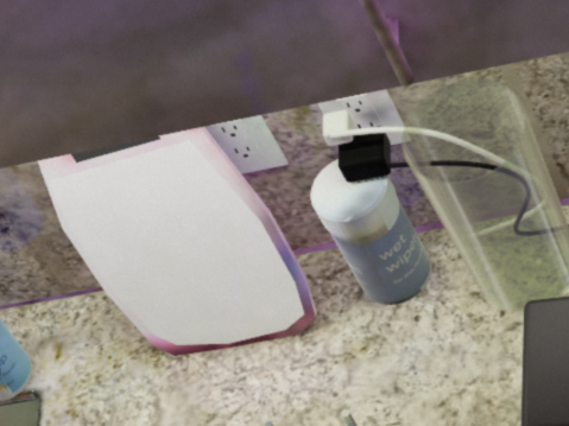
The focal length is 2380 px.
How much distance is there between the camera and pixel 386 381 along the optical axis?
8.127 ft

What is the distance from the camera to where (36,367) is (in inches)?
103.99

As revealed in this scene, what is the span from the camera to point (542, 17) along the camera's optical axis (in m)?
1.842

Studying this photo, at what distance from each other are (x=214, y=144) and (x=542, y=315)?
17.94 inches

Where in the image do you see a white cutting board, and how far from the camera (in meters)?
(127, 197), 2.461 meters

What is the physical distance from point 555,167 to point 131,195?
0.441 metres

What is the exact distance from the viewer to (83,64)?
6.212 ft

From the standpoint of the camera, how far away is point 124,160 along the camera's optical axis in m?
2.433

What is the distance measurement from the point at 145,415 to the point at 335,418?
21.8 centimetres

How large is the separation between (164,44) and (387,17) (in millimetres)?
177

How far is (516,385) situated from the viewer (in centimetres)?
242.3

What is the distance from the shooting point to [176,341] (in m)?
2.571

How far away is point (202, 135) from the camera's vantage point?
240.1 centimetres

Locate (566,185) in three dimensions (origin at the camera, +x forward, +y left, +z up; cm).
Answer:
(251.8, -29.5, 2.9)

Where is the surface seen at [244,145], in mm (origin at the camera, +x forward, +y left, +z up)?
(2450, 41, 70)
